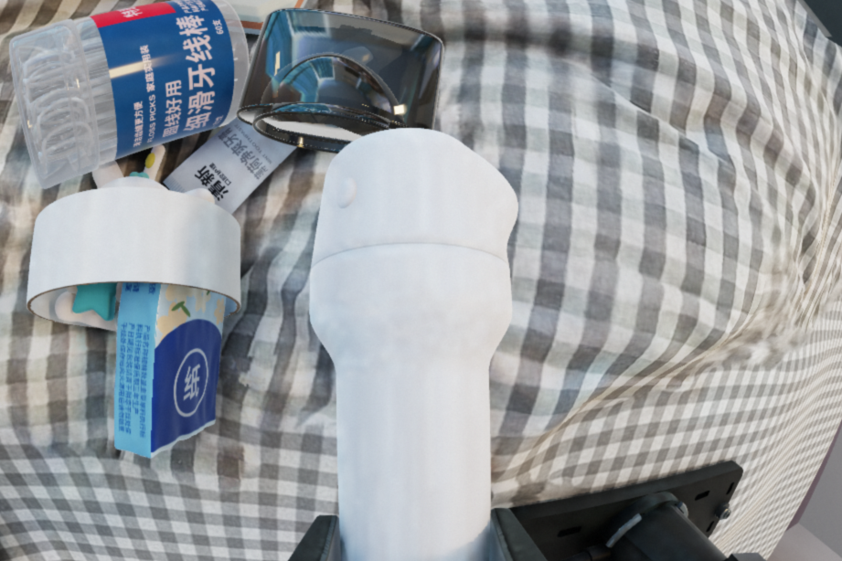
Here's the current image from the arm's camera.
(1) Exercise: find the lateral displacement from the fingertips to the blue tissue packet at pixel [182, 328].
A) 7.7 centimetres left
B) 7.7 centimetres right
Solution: A) 7.7 centimetres left
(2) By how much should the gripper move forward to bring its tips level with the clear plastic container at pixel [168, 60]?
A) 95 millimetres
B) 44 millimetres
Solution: A) 95 millimetres
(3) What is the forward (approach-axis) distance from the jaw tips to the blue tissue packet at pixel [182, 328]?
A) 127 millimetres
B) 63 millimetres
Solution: B) 63 millimetres
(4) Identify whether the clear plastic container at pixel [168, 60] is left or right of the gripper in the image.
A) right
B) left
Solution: B) left
